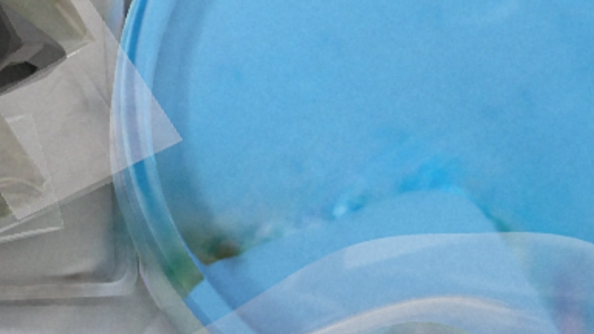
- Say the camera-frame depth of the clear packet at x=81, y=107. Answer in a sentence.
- The depth of the clear packet at x=81, y=107 is 1.04 m.
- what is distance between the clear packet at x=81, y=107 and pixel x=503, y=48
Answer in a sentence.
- A string stretched from the clear packet at x=81, y=107 to pixel x=503, y=48 would measure 0.34 m.
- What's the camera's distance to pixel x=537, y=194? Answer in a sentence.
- The distance from the camera to pixel x=537, y=194 is 1.30 m.
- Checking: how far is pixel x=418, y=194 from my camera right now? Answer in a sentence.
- The estimated depth of pixel x=418, y=194 from the camera is 1.29 m.
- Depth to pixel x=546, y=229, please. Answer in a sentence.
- The z-distance from the camera to pixel x=546, y=229 is 1.29 m.
